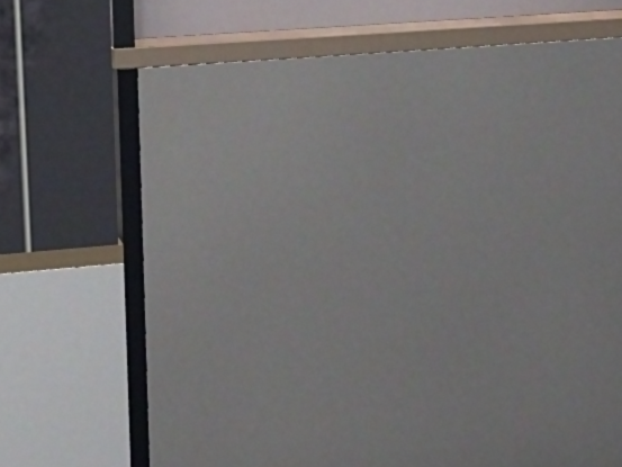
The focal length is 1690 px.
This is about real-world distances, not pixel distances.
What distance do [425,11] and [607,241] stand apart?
0.190 metres

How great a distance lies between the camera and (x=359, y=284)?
105.8 centimetres

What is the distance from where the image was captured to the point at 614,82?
1071 millimetres

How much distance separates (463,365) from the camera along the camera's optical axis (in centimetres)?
109.3

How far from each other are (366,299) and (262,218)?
8.7 cm

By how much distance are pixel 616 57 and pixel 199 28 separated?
26.2 centimetres

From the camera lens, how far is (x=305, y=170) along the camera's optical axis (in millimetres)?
1028

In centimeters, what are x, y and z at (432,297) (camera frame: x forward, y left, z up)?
(107.4, -7.6, -4.0)

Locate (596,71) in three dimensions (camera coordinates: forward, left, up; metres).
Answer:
(1.066, -0.177, 0.101)

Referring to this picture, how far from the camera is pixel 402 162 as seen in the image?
1.044 meters

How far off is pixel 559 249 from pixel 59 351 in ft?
1.062

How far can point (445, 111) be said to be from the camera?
41.10 inches

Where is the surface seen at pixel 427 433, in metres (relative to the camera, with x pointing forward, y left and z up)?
(1.099, -0.074, -0.128)

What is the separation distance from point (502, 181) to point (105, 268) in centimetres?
25.4

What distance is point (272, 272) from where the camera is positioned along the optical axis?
1.039m

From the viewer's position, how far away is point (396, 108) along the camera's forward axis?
3.392 ft

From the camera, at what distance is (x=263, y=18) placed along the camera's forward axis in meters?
1.026
